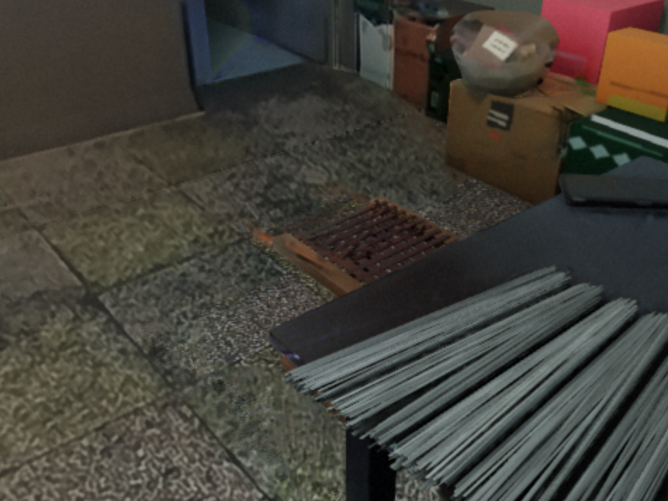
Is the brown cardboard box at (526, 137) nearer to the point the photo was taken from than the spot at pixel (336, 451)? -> No.
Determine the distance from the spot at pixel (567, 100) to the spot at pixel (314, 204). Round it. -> As the crow flies, the spot at pixel (567, 100) to the spot at pixel (314, 204) is 0.8 meters.
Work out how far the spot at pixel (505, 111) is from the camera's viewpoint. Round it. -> The distance from the camera to the spot at pixel (505, 111) is 1.9 meters.
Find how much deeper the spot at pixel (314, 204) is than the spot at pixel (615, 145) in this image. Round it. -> The depth of the spot at pixel (314, 204) minus the depth of the spot at pixel (615, 145) comes out to 0.3 meters.
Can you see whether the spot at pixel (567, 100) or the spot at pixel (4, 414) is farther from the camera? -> Between the spot at pixel (567, 100) and the spot at pixel (4, 414), the greater distance from the camera belongs to the spot at pixel (567, 100).
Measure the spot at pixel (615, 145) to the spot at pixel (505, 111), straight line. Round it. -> distance from the spot at pixel (615, 145) to the spot at pixel (505, 111) is roughly 0.3 meters
